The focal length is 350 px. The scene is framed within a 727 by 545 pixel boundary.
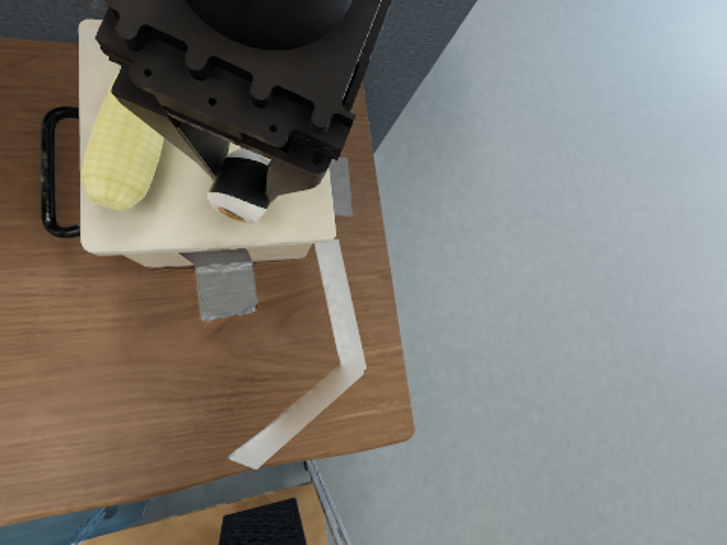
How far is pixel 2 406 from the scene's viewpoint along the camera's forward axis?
0.785 feet

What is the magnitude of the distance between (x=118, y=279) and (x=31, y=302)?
0.063 m

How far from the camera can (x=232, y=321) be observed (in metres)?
0.299

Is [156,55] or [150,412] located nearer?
[156,55]

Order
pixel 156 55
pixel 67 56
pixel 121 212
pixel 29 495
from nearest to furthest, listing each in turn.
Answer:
pixel 156 55 → pixel 121 212 → pixel 29 495 → pixel 67 56

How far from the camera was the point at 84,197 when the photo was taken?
190mm

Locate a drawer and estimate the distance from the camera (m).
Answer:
(50, 202), 0.236 m

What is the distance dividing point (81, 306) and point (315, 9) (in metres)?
0.293

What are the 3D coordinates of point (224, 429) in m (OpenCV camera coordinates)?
(-0.119, 0.132, 0.284)

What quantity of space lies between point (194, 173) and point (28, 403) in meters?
0.222

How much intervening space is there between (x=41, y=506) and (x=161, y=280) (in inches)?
7.18

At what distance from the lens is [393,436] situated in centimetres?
32.7

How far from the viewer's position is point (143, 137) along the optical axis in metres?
0.176

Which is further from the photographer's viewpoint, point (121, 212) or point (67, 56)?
point (67, 56)

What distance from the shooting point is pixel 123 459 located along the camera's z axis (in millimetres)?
258

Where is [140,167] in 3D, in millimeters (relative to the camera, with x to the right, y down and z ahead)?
(-120, -55, 175)

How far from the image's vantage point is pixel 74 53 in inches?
11.52

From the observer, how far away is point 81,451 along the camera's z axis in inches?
9.86
